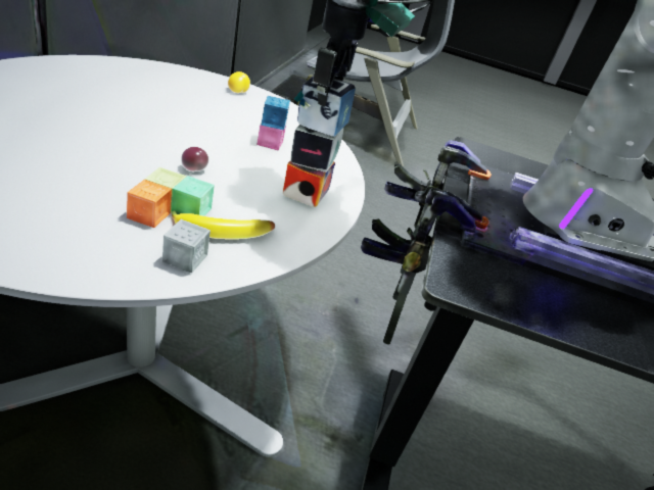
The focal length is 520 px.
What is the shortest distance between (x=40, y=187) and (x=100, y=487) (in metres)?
0.76

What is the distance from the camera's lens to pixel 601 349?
0.68 metres

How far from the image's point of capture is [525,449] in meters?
1.60

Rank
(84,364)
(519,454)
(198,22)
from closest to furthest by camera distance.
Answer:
(84,364), (519,454), (198,22)

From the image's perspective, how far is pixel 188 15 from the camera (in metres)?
2.34

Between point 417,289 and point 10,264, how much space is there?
1625 mm

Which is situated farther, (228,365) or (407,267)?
(228,365)

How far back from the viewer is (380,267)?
2.20 m

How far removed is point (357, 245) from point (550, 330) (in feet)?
5.32

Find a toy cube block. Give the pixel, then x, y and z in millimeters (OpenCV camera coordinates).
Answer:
(306, 180), at (-41, -128, 1021)

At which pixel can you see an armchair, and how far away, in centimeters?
(392,61), 275.5 centimeters

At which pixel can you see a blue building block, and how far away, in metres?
[273, 111], 1.165 metres

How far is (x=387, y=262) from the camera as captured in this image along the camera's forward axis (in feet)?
7.35

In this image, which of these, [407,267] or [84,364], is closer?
[407,267]

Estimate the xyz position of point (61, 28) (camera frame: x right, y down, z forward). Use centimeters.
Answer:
(-81.9, -67.0, 159.4)

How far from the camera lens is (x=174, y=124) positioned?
3.985ft

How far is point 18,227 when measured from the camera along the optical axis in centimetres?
81.8

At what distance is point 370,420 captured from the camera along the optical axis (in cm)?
156.5

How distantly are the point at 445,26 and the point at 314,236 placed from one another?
2.10 meters

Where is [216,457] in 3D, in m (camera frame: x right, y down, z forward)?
(-0.292, 0.561, 1.361)

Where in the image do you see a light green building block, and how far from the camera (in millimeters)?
[166,180], 920 millimeters

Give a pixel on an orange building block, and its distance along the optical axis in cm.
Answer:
(155, 206), 86.4 cm
